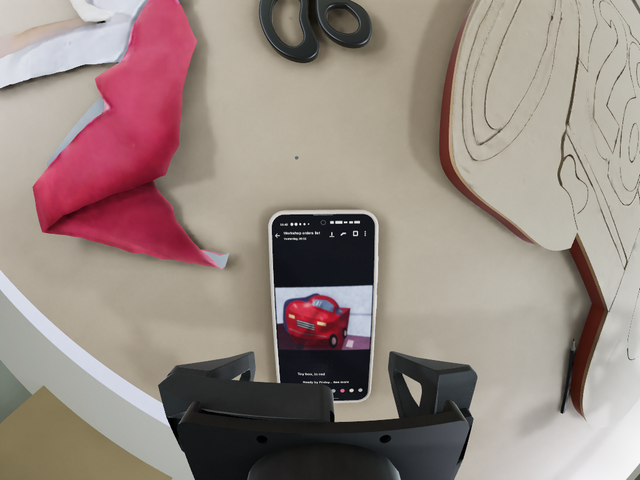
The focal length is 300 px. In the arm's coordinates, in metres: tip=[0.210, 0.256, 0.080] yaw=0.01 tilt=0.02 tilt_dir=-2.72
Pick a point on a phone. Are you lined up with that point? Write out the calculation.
Phone: at (320, 317)
Spot straight below the gripper: (322, 335)
Gap right in the picture ≈ -0.002 m
Gap up in the picture ≈ 0.015 m
Picture right, in the arm's axes = (cos(yaw), sin(yaw)) = (cos(0.01), sin(0.01)) = (1.000, 0.010)
Picture up, in the arm's axes = (-sin(yaw), cos(yaw)) = (-0.010, 1.000)
Move = gap right × picture right + gap up × picture up = -0.002 × (1.000, 0.010) + 0.015 × (-0.010, 1.000) = (-0.002, 0.015) m
New position = tip + move = (0.210, 0.256) + (-0.002, 0.015) = (0.208, 0.271) m
Length of the move = √((-0.002)² + 0.015²) = 0.015 m
Lined up (within 0.02 m)? 0.015 < 0.02, so yes
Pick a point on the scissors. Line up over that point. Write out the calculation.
Scissors: at (309, 50)
Spot straight below the gripper: (322, 335)
Gap right in the picture ≈ -0.010 m
Gap up in the picture ≈ 0.218 m
Picture right, in the arm's axes = (cos(yaw), sin(yaw)) = (cos(0.01), sin(0.01)) = (1.000, 0.010)
Picture up, in the arm's axes = (-sin(yaw), cos(yaw)) = (-0.010, 1.000)
Move = gap right × picture right + gap up × picture up = -0.010 × (1.000, 0.010) + 0.218 × (-0.010, 1.000) = (-0.012, 0.218) m
New position = tip + move = (0.210, 0.256) + (-0.012, 0.218) = (0.198, 0.474) m
Length of the move = √((-0.012)² + 0.218²) = 0.218 m
Lined up to begin with (within 0.02 m)? 0.218 ≥ 0.02, so no
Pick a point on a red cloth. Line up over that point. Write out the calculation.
Red cloth: at (129, 142)
Spot straight below the gripper: (322, 335)
Gap right in the picture ≈ -0.143 m
Gap up in the picture ≈ 0.150 m
Picture right, in the arm's axes = (cos(yaw), sin(yaw)) = (cos(0.01), sin(0.01)) = (1.000, 0.010)
Picture up, in the arm's axes = (-sin(yaw), cos(yaw)) = (-0.010, 1.000)
Move = gap right × picture right + gap up × picture up = -0.143 × (1.000, 0.010) + 0.150 × (-0.010, 1.000) = (-0.144, 0.149) m
New position = tip + move = (0.210, 0.256) + (-0.144, 0.149) = (0.066, 0.405) m
Length of the move = √((-0.144)² + 0.149²) = 0.207 m
Lined up to begin with (within 0.02 m)? 0.207 ≥ 0.02, so no
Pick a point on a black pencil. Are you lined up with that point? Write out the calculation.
Black pencil: at (565, 400)
Spot straight below the gripper: (322, 335)
Gap right in the picture ≈ 0.295 m
Gap up in the picture ≈ -0.122 m
Picture right, in the arm's axes = (cos(yaw), sin(yaw)) = (cos(0.01), sin(0.01)) = (1.000, 0.010)
Picture up, in the arm's axes = (-sin(yaw), cos(yaw)) = (-0.010, 1.000)
Move = gap right × picture right + gap up × picture up = 0.295 × (1.000, 0.010) + (-0.122) × (-0.010, 1.000) = (0.296, -0.119) m
New position = tip + move = (0.210, 0.256) + (0.296, -0.119) = (0.506, 0.137) m
Length of the move = √(0.296² + (-0.119)²) = 0.319 m
Lined up (within 0.02 m)? 0.319 ≥ 0.02, so no
